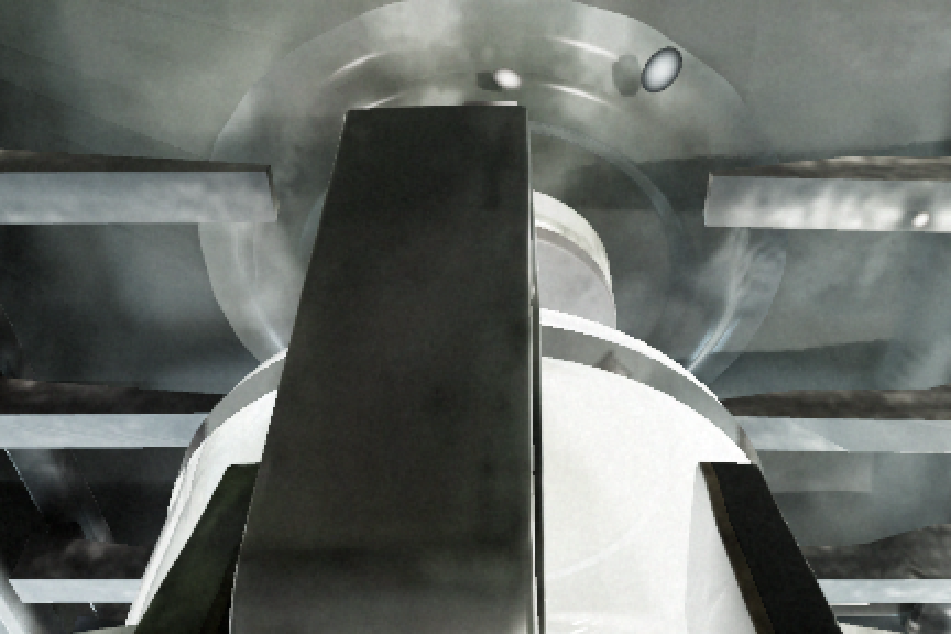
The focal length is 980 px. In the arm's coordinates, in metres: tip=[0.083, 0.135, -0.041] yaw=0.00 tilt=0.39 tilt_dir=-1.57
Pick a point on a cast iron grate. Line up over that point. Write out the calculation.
Cast iron grate: pixel (16, 399)
Where the gripper would land: (496, 251)
Gap right in the picture ≈ -0.104 m
Gap up in the picture ≈ -0.060 m
Picture right, in the arm's axes = (cos(yaw), sin(yaw)) = (cos(0.00), sin(0.00)) = (1.000, 0.000)
Picture up, in the arm's axes = (-sin(yaw), cos(yaw)) = (0.000, 1.000)
Move = gap right × picture right + gap up × picture up = -0.104 × (1.000, 0.000) + (-0.060) × (0.000, 1.000) = (-0.104, -0.060) m
New position = tip + move = (0.083, 0.135) + (-0.104, -0.060) = (-0.021, 0.075) m
Distance to move = √((-0.104)² + (-0.060)²) = 0.120 m
Lined up before the move (within 0.02 m)? 0.120 ≥ 0.02, so no
